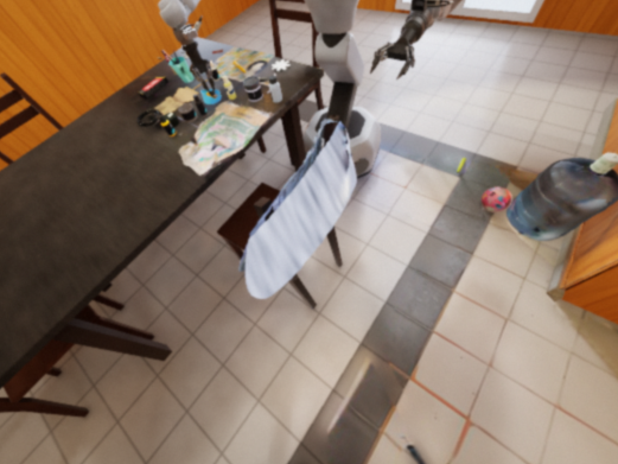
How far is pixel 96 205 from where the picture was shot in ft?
3.186

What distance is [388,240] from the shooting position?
1675 millimetres

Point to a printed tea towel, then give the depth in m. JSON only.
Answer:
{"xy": [220, 132], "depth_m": 1.104}

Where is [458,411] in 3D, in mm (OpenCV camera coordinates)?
(651, 786, 1210)

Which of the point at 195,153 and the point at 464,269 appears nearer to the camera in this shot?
the point at 195,153

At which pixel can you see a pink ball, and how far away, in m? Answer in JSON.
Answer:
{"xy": [490, 201], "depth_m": 1.616}

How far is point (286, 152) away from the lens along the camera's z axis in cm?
218.2

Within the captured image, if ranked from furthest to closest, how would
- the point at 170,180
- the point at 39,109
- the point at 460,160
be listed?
1. the point at 460,160
2. the point at 39,109
3. the point at 170,180

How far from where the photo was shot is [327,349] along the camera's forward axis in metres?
1.387

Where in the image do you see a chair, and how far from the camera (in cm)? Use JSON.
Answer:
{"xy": [40, 368], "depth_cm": 103.2}

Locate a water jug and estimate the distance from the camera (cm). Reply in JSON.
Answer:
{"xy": [571, 182], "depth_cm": 129.1}

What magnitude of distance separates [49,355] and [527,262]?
7.661ft

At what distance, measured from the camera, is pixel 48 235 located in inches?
36.25

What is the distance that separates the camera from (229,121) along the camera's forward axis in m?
1.139

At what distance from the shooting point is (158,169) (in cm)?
103.9

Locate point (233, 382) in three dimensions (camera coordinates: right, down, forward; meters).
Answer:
(-0.392, 0.769, 1.347)

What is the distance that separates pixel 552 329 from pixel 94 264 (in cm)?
195.8

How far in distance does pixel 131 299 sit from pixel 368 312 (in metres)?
1.462

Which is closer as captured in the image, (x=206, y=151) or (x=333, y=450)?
(x=206, y=151)

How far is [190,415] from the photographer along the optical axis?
4.225 feet

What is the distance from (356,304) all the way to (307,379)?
1.493 ft

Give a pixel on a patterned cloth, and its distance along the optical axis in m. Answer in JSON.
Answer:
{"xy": [229, 69], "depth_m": 1.372}
